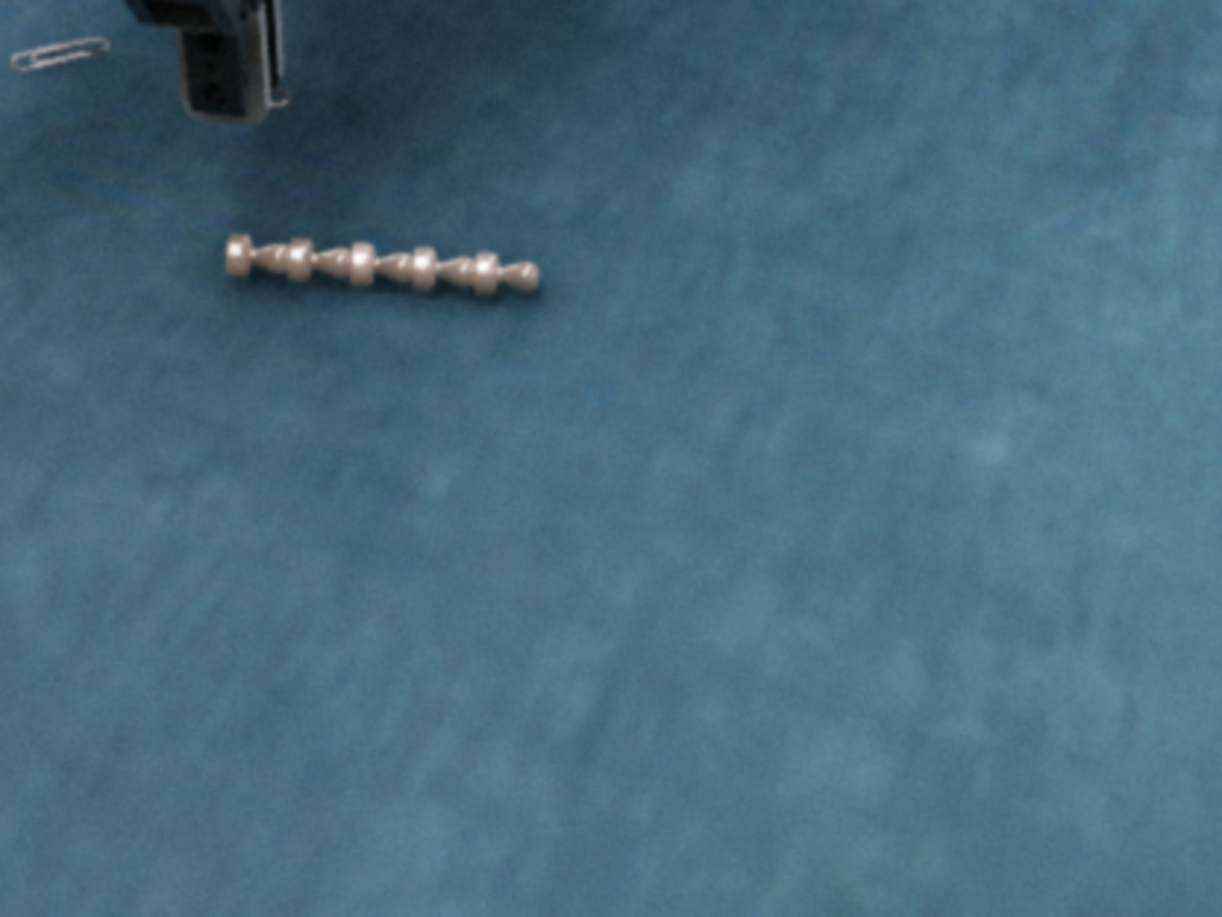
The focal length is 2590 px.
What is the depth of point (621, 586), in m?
0.60
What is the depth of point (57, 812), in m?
0.55
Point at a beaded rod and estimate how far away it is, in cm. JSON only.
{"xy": [406, 271], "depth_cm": 66.6}
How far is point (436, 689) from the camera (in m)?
0.58
